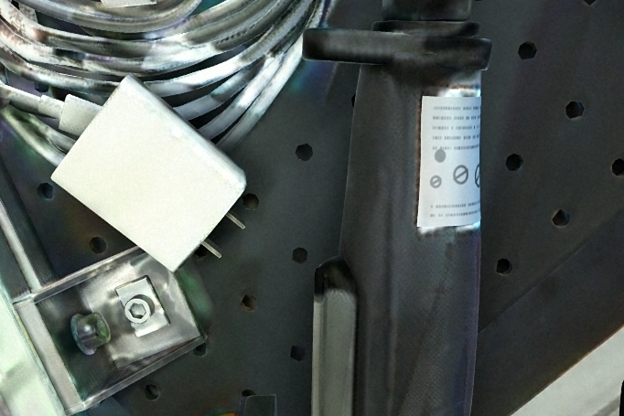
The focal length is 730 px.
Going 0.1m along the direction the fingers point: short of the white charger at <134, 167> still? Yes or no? No
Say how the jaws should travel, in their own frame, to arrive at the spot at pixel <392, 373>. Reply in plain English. The hand-frame displacement from the fingertips to the spot at pixel <392, 373> is 0.005m left, 0.010m down and 0.044m forward.
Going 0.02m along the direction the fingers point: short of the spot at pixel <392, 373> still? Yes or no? Yes
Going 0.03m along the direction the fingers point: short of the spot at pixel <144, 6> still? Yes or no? Yes
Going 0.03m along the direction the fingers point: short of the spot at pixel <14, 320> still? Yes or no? Yes
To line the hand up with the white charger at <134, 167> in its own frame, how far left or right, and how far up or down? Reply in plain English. Aligning the claw with the white charger at <134, 167> in the end effector's frame takes 0.081m left and 0.048m up.
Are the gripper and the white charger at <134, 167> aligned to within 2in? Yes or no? No
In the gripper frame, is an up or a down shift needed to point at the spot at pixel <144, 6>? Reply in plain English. For pointing at the spot at pixel <144, 6>, the required vertical shift in the tool frame is up.
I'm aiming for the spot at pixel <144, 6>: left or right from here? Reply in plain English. To reach the spot at pixel <144, 6>, the hand has to go left.
